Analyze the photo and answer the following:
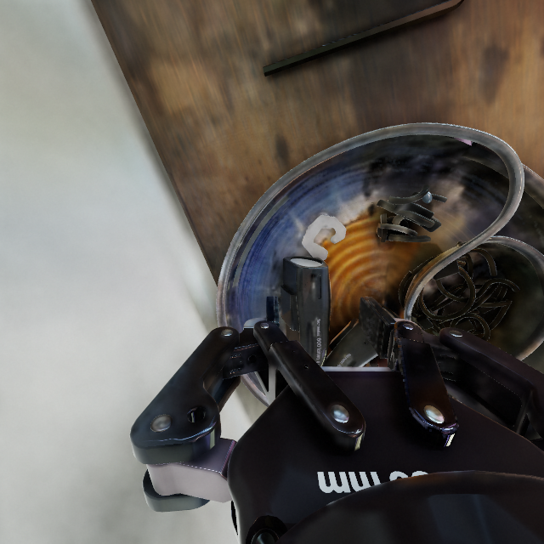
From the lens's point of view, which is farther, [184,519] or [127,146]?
[127,146]

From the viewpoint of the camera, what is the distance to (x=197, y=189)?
220 millimetres

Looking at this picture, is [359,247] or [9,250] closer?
[9,250]

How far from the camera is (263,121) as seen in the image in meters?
0.195

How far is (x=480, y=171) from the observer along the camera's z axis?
16.6 centimetres

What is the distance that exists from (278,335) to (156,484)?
0.204 feet

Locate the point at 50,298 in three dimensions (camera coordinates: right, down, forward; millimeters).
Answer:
(-95, 12, 104)

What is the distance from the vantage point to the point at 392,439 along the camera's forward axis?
6.5cm

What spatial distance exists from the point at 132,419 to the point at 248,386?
0.121m

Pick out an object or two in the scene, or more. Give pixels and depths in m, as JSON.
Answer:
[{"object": "tangled gray strips", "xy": [393, 232], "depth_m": 0.191}, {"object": "white hook", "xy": [321, 223], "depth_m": 0.199}, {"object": "thin black bar", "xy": [425, 16], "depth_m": 0.158}]

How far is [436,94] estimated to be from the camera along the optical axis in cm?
17.5

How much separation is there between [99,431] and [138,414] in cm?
2.2

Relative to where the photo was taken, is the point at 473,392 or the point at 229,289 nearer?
the point at 473,392

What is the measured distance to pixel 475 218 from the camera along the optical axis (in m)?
0.187

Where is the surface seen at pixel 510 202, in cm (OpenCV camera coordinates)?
(14.4, -4.2, 14.7)

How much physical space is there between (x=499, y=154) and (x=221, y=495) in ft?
0.701

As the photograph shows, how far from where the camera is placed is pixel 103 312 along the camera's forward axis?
0.412 feet

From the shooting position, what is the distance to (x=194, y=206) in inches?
8.92
